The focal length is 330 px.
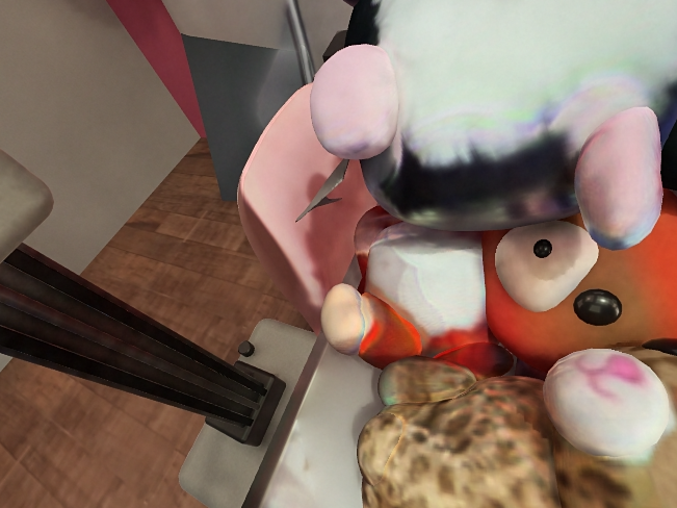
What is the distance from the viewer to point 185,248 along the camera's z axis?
1.567 m

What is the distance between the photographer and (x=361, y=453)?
169 millimetres

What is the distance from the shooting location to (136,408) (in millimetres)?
1147

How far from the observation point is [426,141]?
13.1cm

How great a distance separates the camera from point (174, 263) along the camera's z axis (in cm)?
152.5

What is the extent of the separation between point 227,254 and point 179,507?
90.6 cm

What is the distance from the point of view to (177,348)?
51.0 centimetres

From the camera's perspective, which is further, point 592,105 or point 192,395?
point 192,395

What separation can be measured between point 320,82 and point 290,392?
83.8cm

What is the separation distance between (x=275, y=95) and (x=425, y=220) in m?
1.458

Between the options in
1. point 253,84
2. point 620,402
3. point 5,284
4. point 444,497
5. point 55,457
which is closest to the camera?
point 620,402

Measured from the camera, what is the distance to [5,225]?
21.6 centimetres

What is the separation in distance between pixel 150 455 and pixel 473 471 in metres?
1.255

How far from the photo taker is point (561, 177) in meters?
0.138

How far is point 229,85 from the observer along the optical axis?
1477 mm

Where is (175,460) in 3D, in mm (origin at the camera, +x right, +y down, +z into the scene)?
(-513, 646, 1013)

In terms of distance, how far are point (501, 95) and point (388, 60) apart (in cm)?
4.6

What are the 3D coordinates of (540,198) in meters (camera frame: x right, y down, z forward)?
(0.089, -0.025, 0.147)

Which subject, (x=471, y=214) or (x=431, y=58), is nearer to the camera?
(x=431, y=58)

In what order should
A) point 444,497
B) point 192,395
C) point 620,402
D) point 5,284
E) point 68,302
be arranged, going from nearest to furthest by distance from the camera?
point 620,402 → point 444,497 → point 5,284 → point 68,302 → point 192,395

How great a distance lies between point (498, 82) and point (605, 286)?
0.107m

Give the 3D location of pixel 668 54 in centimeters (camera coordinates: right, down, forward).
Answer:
(10.7, -6.5, 10.9)

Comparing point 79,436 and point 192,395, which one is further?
point 79,436
